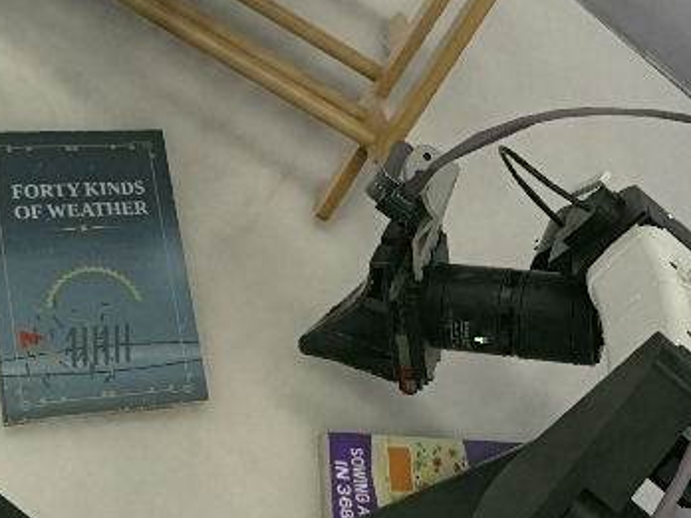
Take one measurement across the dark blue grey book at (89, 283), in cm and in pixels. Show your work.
Real size ~ 21.2 cm
Edges: (71, 131), (106, 414)
Size in pixels = sqrt((106 - 71)**2 + (414 - 131)**2) = 285 px
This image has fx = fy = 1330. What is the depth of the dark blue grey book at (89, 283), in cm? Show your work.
Depth = focal length * real size / size in pixels = 1330 * 21.2 / 285 = 98.9 cm
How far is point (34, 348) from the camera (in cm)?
91.5
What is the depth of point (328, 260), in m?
1.05
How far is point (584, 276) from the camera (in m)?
0.78
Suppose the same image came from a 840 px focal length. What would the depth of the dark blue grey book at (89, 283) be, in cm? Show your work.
Depth = focal length * real size / size in pixels = 840 * 21.2 / 285 = 62.5 cm
